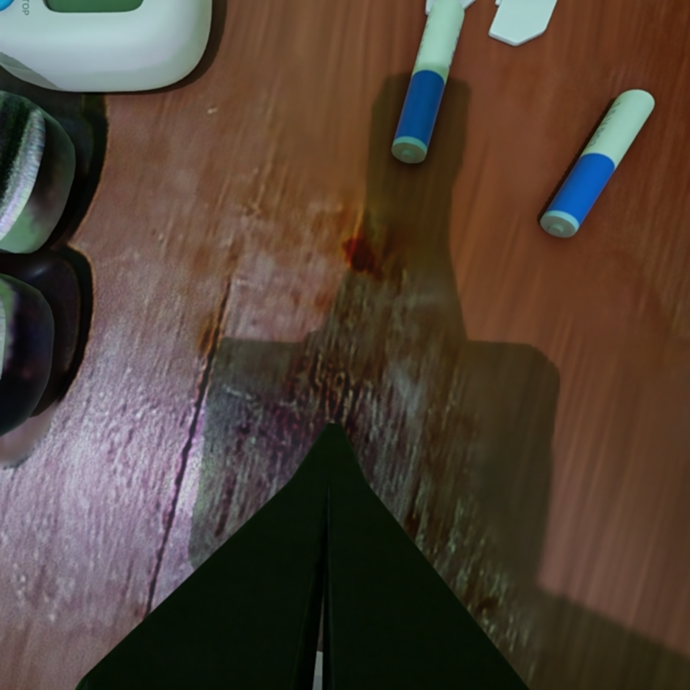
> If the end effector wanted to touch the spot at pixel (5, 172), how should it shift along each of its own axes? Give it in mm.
Go 85mm to the left, 70mm up and 21mm forward.
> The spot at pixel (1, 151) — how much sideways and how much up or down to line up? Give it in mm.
Shift 86mm to the left and 75mm up.
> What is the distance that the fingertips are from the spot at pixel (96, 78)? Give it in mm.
Something like 122mm.
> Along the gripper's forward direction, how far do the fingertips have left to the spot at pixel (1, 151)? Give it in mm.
Something like 24mm.
